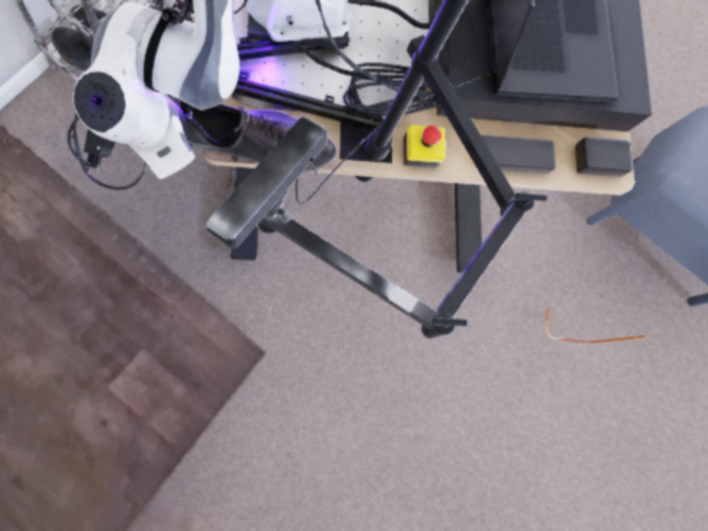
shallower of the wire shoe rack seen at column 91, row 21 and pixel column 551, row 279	The wire shoe rack seen at column 91, row 21.
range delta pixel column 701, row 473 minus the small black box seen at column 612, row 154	0.8m.
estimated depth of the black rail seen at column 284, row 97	1.2m.
